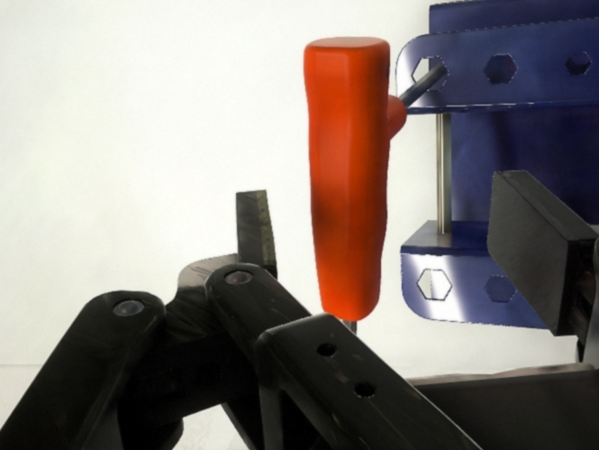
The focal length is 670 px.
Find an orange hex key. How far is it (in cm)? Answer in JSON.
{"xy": [355, 142], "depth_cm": 15.7}
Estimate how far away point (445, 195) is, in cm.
24.4
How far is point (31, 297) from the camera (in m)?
0.427
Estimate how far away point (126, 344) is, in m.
0.100
